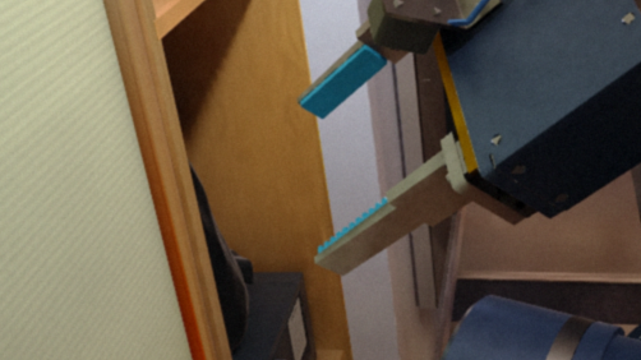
Q1. Which one's further back, the spot at pixel <13, 354> or the spot at pixel <152, 139>?
A1. the spot at pixel <152, 139>

Q2. From the camera, how far is the spot at pixel <17, 58>?
A2. 50.2 centimetres

Q3. Estimate the distance from the camera to the spot at pixel <169, 255>.
A3. 69.3 centimetres

Q4. How big is the depth gap between the spot at pixel <146, 175> and the spot at pixel <390, 13>?
A4. 33.2 centimetres

Q5. Could you work out the distance between the spot at pixel <17, 58> and the spot at pixel <13, 354>?
A5. 16.8 centimetres

Q6. Depth estimate for the spot at pixel <503, 313>, please.
A6. 25.4 centimetres

